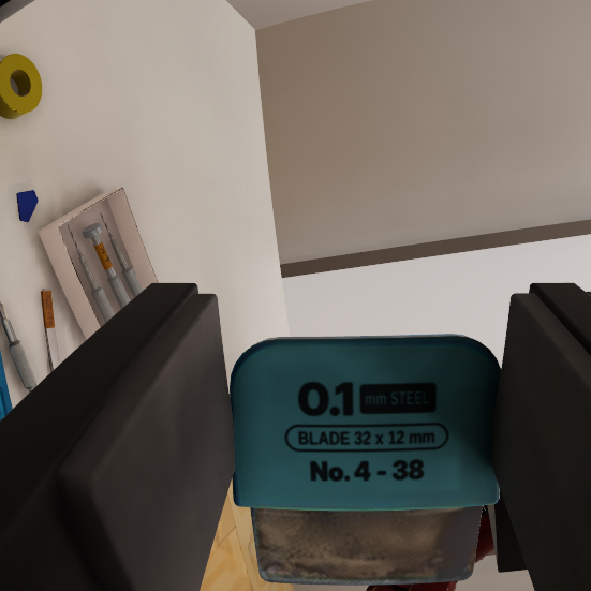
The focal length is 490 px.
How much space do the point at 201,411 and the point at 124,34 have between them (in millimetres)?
525

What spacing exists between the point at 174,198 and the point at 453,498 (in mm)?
519

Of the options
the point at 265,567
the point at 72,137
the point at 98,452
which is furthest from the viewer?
the point at 72,137

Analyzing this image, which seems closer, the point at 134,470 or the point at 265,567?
the point at 134,470

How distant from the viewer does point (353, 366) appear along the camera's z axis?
0.068m

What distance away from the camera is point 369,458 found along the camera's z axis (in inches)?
2.66

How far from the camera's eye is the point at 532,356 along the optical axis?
0.166 ft

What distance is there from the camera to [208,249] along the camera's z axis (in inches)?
23.78

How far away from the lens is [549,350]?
0.045m

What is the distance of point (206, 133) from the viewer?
62.3 centimetres

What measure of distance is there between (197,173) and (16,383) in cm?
36.2

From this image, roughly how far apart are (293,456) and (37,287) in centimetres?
33.8

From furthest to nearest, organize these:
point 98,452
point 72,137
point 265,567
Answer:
1. point 72,137
2. point 265,567
3. point 98,452

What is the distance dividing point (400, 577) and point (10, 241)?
34.7 centimetres

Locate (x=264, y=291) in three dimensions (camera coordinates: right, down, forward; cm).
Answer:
(-4.7, -0.6, 75.0)

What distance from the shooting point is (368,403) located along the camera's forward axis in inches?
2.66

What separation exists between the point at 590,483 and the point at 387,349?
3.6 centimetres

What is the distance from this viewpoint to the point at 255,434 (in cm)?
7.0

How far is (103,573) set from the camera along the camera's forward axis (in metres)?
0.034

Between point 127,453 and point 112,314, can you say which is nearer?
point 127,453

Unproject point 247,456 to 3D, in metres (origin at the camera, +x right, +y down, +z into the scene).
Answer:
(-0.007, 0.023, 0.070)

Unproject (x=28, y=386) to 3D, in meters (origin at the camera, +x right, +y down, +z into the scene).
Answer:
(-0.190, 0.065, 0.312)

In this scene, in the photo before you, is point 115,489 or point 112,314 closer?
point 115,489
